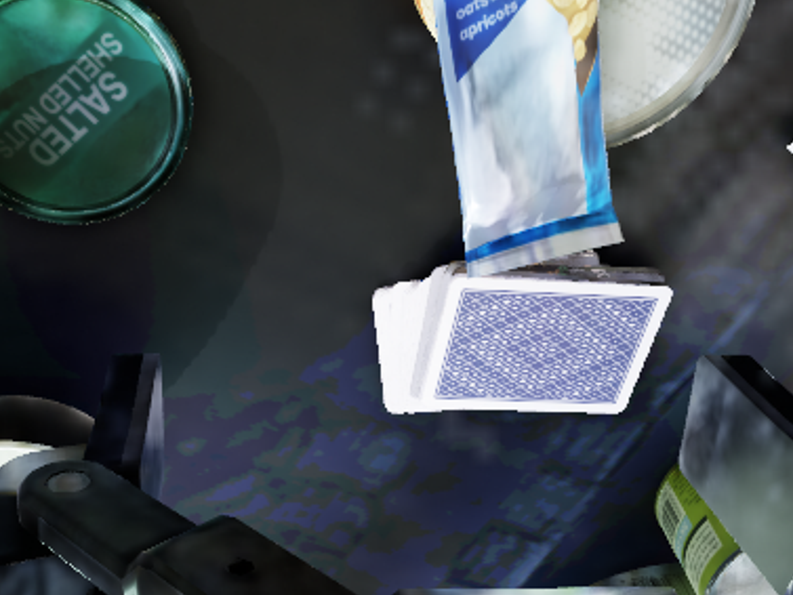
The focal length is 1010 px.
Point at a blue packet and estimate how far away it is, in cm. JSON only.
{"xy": [535, 62], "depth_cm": 26.8}
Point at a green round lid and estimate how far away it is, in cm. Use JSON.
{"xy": [32, 57], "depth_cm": 32.7}
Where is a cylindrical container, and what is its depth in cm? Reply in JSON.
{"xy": [724, 28], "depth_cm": 28.4}
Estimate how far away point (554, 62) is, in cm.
26.9
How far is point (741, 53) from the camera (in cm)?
35.2
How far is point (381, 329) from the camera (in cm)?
41.0
